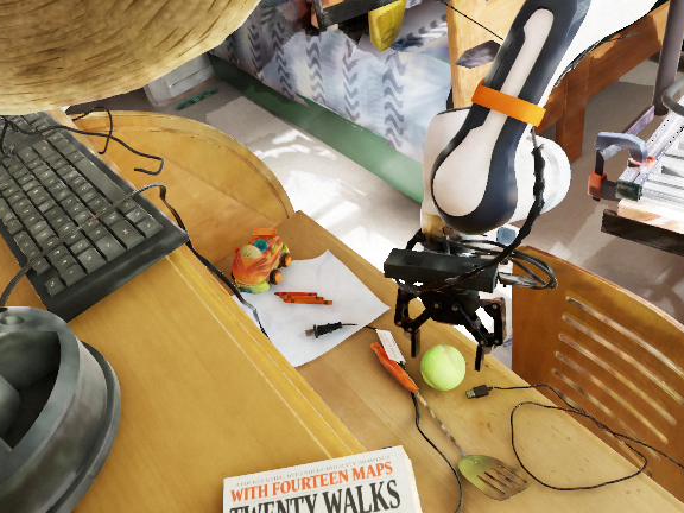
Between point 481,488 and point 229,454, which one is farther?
point 481,488

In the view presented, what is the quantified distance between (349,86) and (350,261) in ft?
4.334

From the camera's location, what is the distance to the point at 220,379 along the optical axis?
1.300 feet

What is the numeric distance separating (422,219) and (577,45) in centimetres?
28.2

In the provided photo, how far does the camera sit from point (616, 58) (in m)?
2.098

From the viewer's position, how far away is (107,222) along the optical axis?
1.703 ft

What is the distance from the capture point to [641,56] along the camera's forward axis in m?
2.189

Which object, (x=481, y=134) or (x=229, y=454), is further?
(x=481, y=134)

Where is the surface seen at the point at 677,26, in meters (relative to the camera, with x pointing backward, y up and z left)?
(-1.109, 0.427, -0.623)

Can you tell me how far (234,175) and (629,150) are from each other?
0.699 meters

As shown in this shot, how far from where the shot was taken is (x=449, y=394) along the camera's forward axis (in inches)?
32.68

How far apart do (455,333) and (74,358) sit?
646mm

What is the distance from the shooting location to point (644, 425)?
869mm

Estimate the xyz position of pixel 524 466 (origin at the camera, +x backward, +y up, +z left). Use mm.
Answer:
(-739, -263, -228)

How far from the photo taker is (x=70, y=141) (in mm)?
666

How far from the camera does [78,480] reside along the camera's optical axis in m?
0.350

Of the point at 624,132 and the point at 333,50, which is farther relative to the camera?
the point at 333,50
